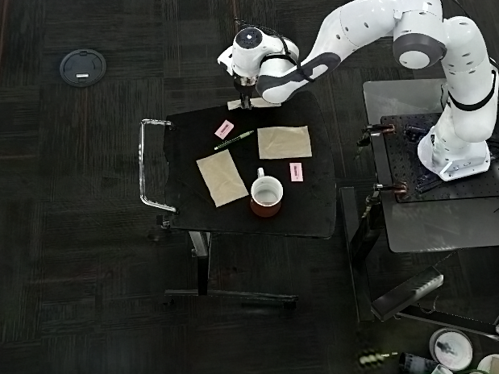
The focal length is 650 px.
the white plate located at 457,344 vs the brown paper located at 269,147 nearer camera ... The brown paper.
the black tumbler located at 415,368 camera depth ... 8.6 feet.
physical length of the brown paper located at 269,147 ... 0.5 feet.
